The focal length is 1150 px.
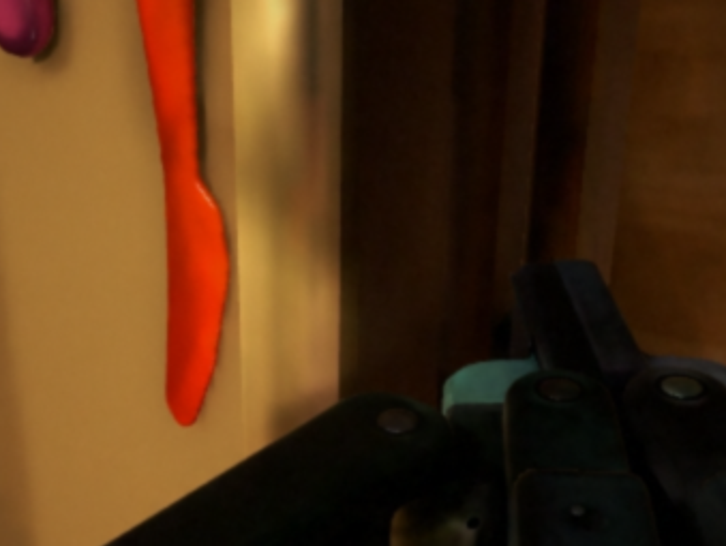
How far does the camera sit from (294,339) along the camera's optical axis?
176 millimetres

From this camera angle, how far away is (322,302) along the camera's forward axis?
0.17 metres

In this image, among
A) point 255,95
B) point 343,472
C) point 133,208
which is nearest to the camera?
point 343,472

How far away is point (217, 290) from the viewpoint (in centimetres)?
31.9

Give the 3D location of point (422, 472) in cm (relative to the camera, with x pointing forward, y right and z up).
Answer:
(11.5, 0.6, -2.0)

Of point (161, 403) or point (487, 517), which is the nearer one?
point (487, 517)

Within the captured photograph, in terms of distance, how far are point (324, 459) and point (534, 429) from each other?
0.02 m

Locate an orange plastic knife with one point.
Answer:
(191, 238)

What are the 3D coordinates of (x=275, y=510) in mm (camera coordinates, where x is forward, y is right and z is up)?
(105, -8, -22)

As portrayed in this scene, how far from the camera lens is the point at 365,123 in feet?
0.54

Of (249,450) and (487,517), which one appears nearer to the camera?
(487,517)

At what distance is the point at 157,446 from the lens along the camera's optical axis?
0.35 meters

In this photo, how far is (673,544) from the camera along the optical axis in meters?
0.13

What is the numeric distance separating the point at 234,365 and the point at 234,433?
2.3 cm

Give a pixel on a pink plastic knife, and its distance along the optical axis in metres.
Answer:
[13,20], 0.313 metres

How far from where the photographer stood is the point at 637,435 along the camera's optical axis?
0.403 feet

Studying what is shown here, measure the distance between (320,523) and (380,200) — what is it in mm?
74

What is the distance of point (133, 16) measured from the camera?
30.8cm

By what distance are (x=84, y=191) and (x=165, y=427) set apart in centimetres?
7.5
